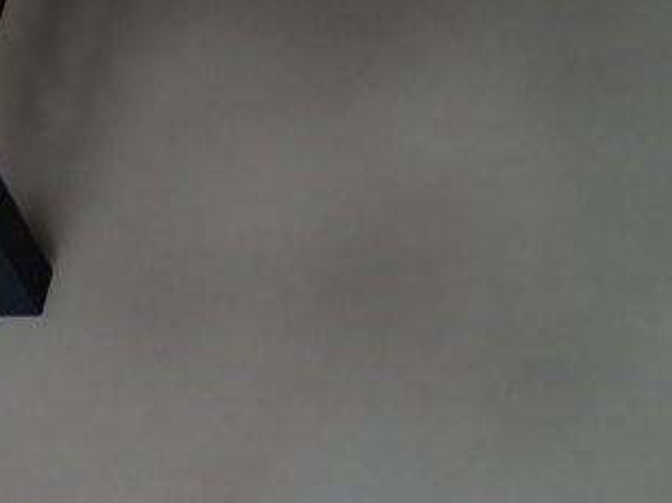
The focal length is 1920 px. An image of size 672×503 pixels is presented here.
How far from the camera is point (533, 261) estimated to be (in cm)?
97.7

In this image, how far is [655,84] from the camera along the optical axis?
1028mm

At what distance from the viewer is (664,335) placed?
0.94m

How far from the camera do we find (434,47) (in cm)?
107.5

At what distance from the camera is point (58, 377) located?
0.99m

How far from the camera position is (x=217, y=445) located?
952 mm

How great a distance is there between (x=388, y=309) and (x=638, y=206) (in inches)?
5.48

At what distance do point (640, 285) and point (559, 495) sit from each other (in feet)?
0.40

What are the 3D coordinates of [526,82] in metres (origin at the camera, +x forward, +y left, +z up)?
(1.047, -0.104, 0.093)

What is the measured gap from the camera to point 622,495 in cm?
89.1

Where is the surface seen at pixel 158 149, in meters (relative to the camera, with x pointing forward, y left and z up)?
(1.071, 0.098, 0.057)

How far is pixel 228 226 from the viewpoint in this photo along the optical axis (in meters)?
1.03

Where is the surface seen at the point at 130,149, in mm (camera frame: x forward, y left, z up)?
(1075, 114, 57)

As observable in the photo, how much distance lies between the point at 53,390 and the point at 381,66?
0.26 metres

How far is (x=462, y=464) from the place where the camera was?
0.92m
